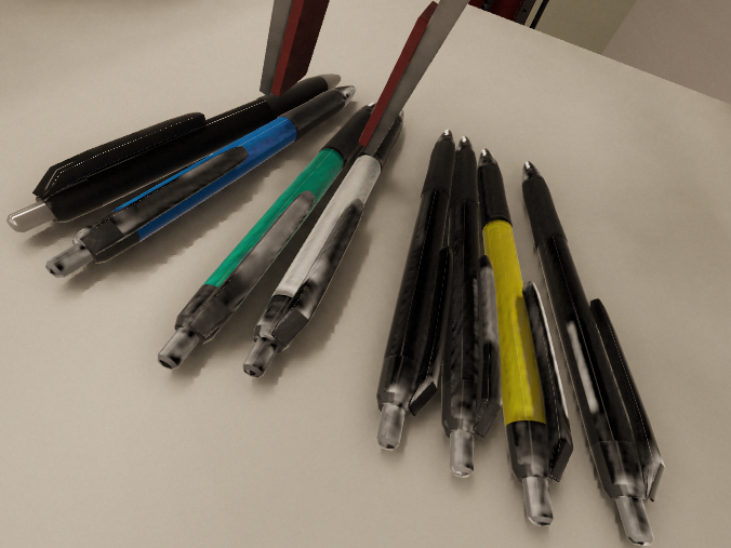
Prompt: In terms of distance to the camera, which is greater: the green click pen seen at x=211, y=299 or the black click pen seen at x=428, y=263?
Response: black click pen

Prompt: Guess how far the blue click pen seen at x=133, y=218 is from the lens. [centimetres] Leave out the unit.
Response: 9.4

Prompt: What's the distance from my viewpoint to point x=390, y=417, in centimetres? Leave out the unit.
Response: 8.3

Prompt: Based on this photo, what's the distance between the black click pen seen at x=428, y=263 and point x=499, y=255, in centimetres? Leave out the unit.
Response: 2.7

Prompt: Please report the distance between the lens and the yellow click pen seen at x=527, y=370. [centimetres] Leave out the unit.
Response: 9.6

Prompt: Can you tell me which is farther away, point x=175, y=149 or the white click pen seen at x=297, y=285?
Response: point x=175, y=149

